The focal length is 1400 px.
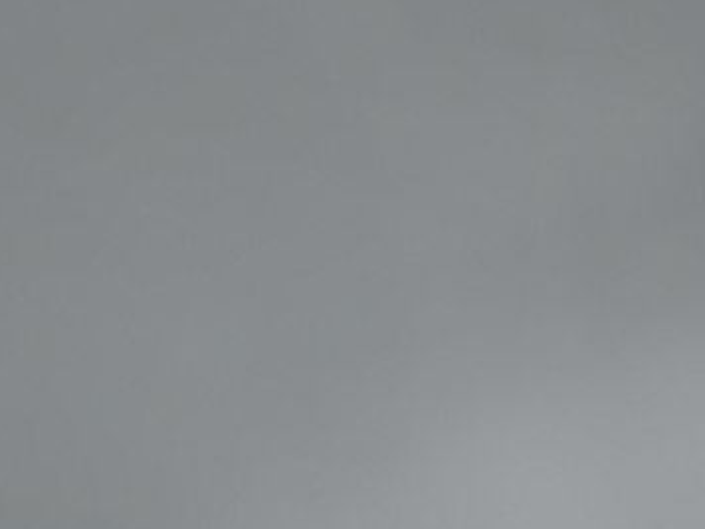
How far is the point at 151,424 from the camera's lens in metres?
0.276

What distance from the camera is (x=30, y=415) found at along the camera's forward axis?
0.263 meters

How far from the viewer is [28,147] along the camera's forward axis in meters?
0.242

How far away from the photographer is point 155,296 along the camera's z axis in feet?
0.869

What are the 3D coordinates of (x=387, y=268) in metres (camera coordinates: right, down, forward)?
(0.007, 0.001, 0.286)

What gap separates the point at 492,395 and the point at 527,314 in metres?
0.020

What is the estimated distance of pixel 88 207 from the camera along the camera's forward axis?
0.825ft

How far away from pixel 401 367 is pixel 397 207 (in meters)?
0.037

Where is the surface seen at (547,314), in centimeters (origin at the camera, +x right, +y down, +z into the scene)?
(4.2, 1.1, 31.0)

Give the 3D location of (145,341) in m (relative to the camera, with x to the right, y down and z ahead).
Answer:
(-0.040, 0.015, 0.268)

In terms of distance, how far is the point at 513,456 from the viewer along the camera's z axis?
0.323 metres

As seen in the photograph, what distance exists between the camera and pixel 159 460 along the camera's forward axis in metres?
0.281

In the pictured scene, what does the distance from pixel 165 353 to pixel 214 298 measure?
15 mm

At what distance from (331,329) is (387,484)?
0.044m

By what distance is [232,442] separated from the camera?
28.7 cm

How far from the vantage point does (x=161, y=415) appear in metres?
0.276
